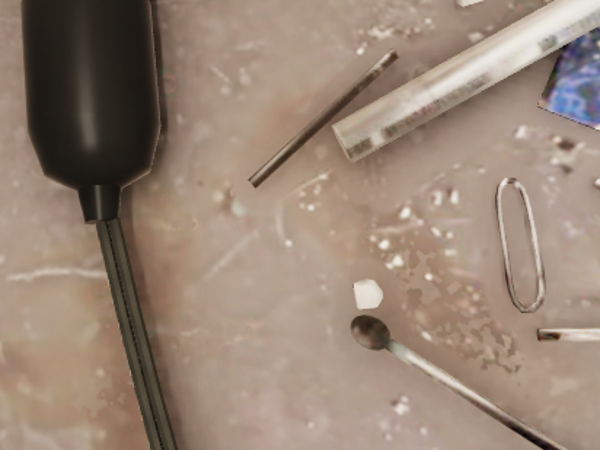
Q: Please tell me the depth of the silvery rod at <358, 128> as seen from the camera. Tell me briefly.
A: Estimated at 5.4 inches.
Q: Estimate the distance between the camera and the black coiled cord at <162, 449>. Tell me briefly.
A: Close to 5.1 inches.
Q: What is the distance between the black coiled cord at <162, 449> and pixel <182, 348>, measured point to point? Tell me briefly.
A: Estimated: 0.8 inches.
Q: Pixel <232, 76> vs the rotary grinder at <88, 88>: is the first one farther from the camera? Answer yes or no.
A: yes
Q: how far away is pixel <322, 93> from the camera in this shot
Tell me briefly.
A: That's 5.8 inches.
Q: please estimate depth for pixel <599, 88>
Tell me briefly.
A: Close to 5.6 inches.
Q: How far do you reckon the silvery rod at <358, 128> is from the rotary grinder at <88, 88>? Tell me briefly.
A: ~1.9 inches
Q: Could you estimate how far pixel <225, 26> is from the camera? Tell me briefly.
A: The depth is 6.0 inches.
